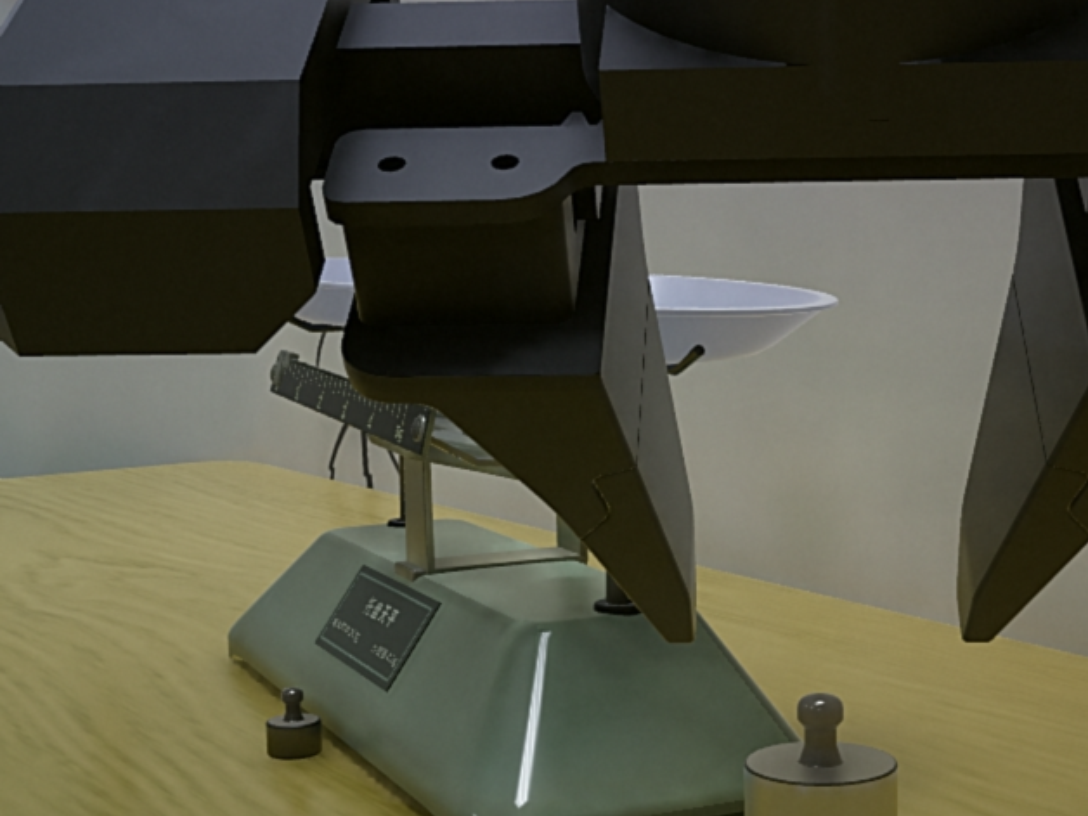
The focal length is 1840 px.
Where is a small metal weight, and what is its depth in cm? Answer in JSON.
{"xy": [284, 738], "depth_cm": 37.9}
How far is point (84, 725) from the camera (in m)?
0.411
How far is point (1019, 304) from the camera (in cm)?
23.2
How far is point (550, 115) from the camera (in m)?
0.203
